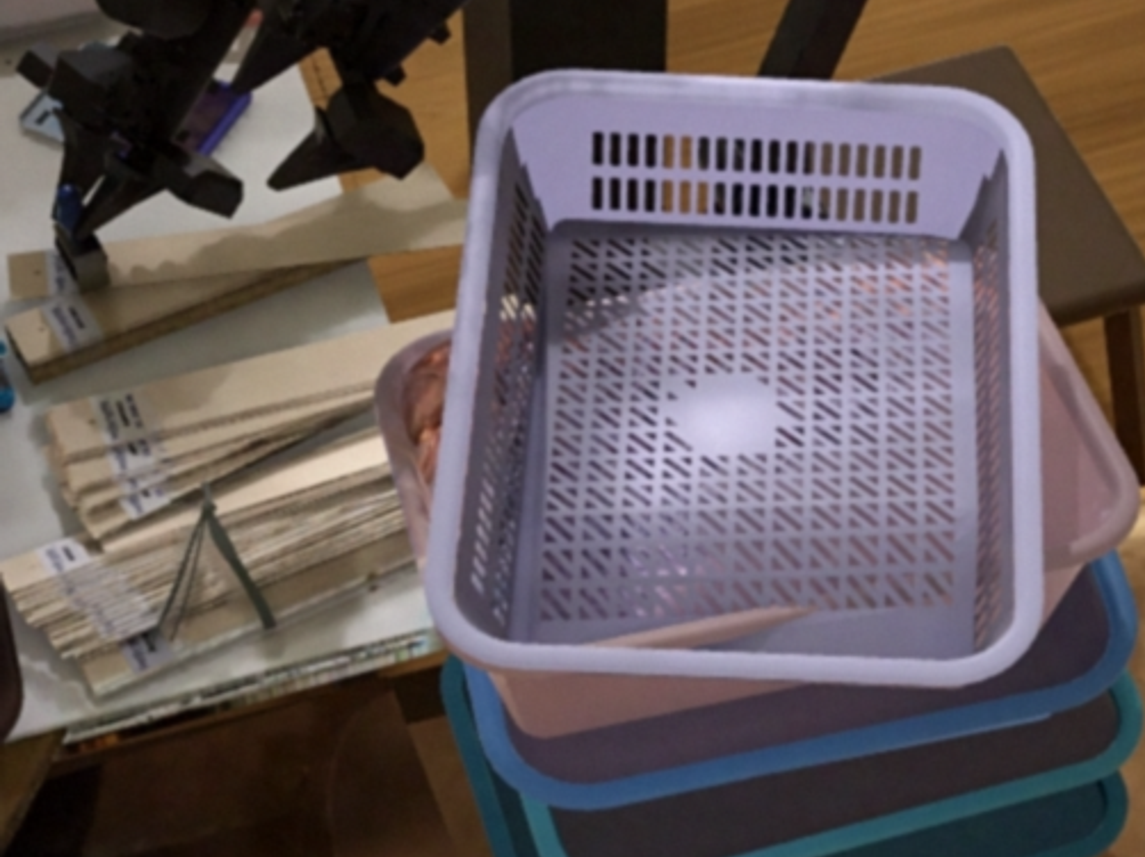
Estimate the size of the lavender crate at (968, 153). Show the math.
Actual size ≈ 34.5 cm
Edges: (449, 366), (1039, 391)
Size in pixels = √((1039 − 449)² + (391 − 366)²) = 591 px
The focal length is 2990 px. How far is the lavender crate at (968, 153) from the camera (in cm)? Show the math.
Depth = focal length × actual size / size in pixels = 2990 × 34.5 / 591 = 174.5 cm
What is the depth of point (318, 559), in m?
2.043
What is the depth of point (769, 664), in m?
1.637
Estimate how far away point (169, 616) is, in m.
2.000
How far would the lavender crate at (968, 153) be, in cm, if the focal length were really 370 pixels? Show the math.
Depth = focal length × actual size / size in pixels = 370 × 34.5 / 591 = 21.6 cm
